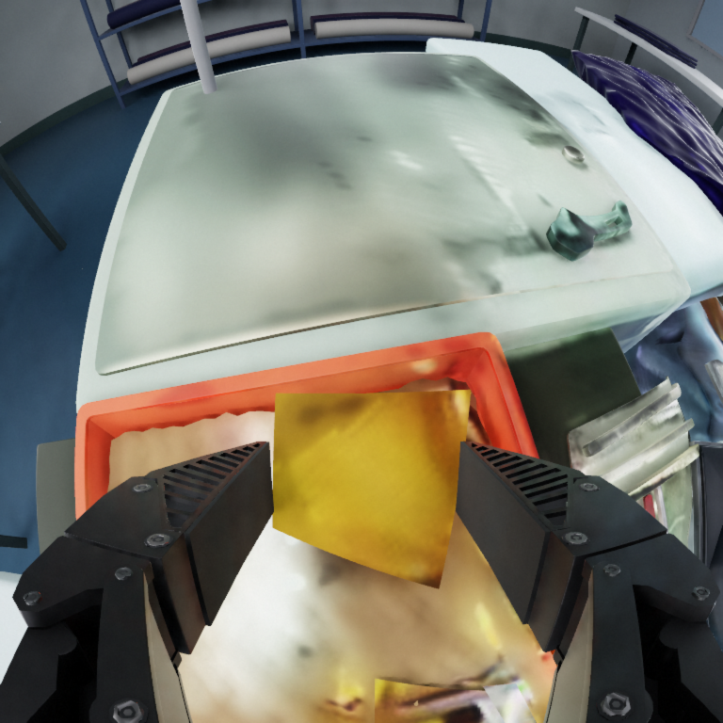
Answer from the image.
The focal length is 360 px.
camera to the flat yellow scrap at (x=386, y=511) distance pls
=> Approx. 12.4 cm.
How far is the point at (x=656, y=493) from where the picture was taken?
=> Approx. 16.7 cm.
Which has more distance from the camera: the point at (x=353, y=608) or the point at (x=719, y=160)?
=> The point at (x=719, y=160).
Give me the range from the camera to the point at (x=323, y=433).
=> Approx. 13.4 cm.
